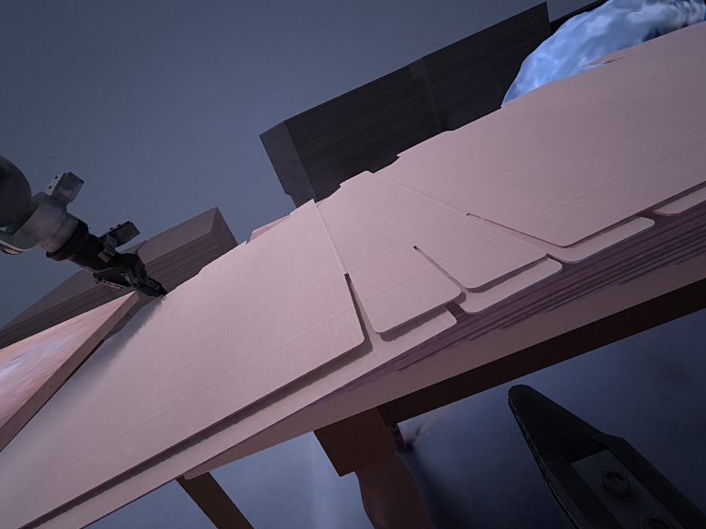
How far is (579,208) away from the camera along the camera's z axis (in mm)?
202

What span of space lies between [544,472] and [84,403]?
365mm

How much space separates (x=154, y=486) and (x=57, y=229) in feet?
1.467

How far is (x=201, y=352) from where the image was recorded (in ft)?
0.863

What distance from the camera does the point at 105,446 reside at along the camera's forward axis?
0.690 ft

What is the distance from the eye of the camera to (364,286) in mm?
226

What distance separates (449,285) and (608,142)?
177mm

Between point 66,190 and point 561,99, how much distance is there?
664 millimetres

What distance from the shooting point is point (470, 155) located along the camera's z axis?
380mm

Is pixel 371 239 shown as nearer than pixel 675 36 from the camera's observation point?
Yes

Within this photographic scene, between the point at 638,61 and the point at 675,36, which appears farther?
the point at 675,36

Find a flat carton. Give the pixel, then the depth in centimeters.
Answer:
(226, 331), 27.3 centimeters

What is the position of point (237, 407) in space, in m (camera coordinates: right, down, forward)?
(-0.062, 0.076, 0.180)

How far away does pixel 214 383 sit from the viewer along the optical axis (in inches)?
8.39

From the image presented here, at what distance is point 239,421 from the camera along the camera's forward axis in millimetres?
177

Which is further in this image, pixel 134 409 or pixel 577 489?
pixel 134 409

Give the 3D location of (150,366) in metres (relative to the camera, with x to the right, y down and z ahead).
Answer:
(-0.180, 0.090, 0.292)

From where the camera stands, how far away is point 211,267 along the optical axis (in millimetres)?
526
